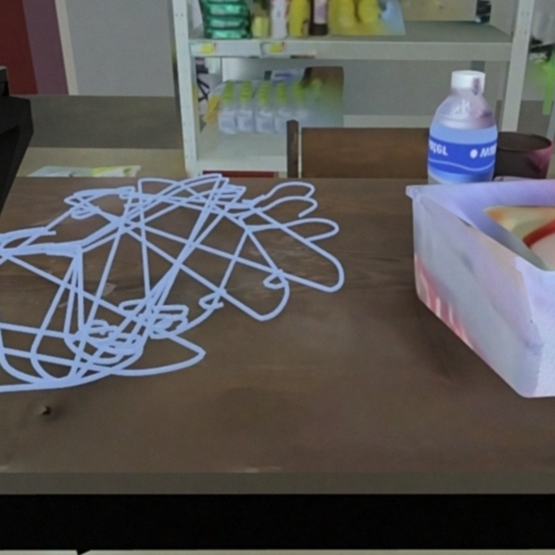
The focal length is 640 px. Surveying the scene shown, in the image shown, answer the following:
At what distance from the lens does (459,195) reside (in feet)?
2.056

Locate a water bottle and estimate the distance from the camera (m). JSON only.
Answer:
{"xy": [467, 151], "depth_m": 0.621}

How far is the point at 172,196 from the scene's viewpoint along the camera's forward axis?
88.5cm

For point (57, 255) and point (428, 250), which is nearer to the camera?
point (428, 250)

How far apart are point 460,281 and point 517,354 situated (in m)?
0.087

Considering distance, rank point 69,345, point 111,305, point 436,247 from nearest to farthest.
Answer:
1. point 69,345
2. point 436,247
3. point 111,305

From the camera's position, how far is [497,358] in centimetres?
54.3

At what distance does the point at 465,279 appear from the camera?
0.562 meters

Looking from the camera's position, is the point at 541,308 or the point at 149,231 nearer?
the point at 541,308

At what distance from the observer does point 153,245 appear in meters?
0.760

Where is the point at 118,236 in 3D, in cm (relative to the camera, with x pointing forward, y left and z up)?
(73.9, 17.9, 4.8)

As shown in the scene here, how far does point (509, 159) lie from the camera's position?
0.788m

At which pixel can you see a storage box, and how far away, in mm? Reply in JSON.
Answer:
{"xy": [516, 268], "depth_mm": 478}

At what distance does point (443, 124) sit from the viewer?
24.59 inches

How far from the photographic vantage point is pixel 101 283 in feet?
2.097

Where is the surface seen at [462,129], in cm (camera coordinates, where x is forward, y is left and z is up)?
(61.4, -18.1, 14.4)

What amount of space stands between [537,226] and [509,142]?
13.01 inches

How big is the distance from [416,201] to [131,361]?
0.296 m

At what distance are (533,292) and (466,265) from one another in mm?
89
